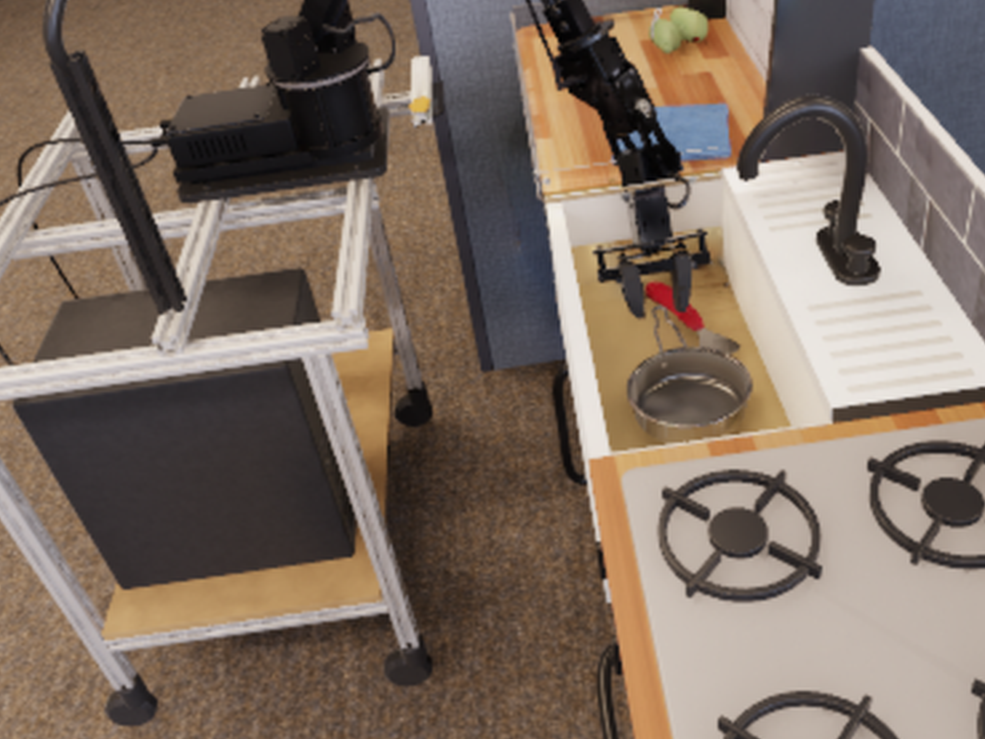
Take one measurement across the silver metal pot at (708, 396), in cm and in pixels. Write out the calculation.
Physical span: about 9.6 cm
Edge pixels: (643, 361), (736, 429)
Apparent span = sqrt((736 - 643)^2 + (429 - 361)^2) = 115 px
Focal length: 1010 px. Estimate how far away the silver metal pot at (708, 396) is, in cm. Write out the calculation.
Depth = focal length * physical span / apparent span = 1010 * 9.6 / 115 = 84.3 cm
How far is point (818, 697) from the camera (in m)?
0.491
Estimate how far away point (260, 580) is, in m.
1.053
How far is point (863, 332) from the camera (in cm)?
71.5
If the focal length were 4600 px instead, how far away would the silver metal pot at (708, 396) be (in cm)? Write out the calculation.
Depth = focal length * physical span / apparent span = 4600 * 9.6 / 115 = 384.0 cm
